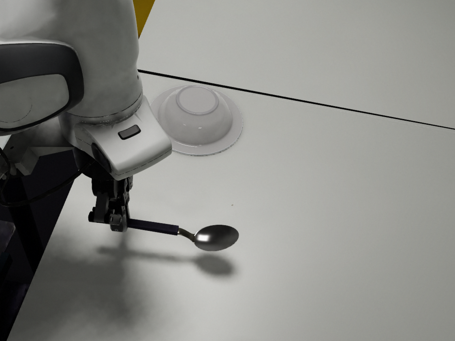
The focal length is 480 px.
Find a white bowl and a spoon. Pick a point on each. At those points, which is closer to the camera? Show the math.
White bowl: pixel (204, 131), depth ≈ 77.9 cm
Spoon: pixel (204, 239), depth ≈ 63.8 cm
Depths: 63.8 < 77.9
Closer: spoon
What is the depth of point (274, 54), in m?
0.966
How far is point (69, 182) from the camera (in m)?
0.468
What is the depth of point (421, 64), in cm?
99.2
